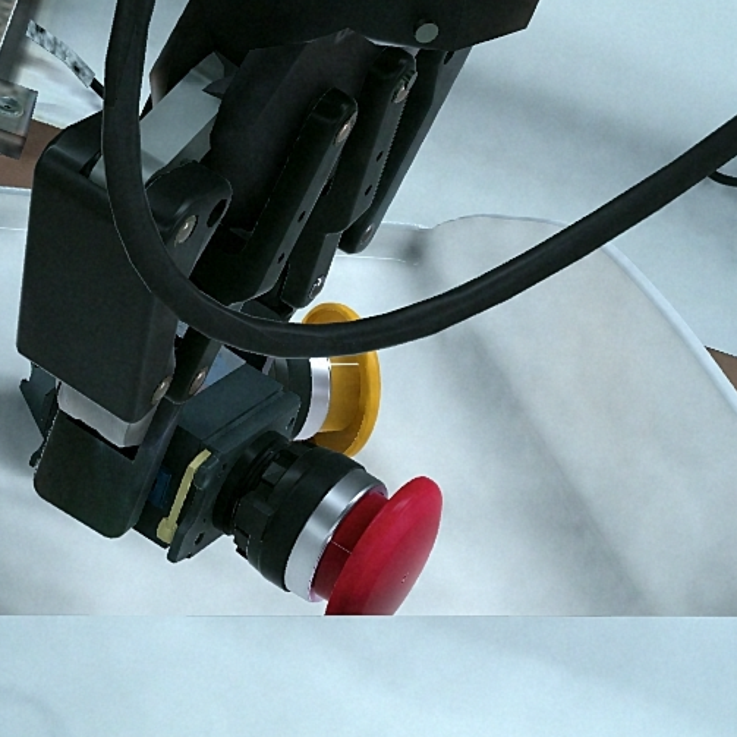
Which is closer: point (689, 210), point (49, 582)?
Point (49, 582).
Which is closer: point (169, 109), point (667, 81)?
Point (169, 109).
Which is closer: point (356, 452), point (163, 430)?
Point (163, 430).
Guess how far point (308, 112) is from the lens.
Around 48.5 centimeters.
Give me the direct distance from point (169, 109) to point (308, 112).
That's roughly 3.3 centimeters.
